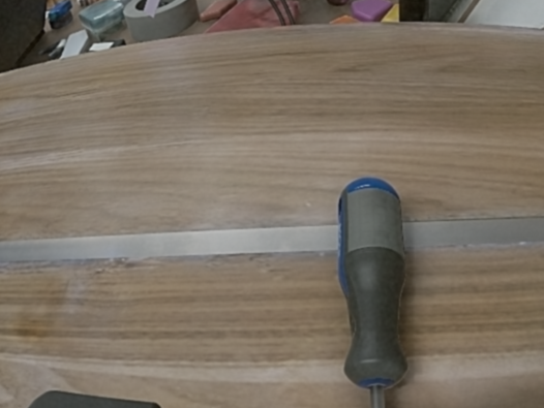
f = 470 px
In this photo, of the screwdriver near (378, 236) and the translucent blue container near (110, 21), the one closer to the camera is the screwdriver.
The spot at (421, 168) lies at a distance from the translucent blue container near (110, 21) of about 0.680m.
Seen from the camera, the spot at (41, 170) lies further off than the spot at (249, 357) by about 0.134m.
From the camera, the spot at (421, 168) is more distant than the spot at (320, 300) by 0.049m.
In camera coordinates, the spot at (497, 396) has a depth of 0.186m.
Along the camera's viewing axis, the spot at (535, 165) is 0.274m out.
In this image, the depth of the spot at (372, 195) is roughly 0.233m.
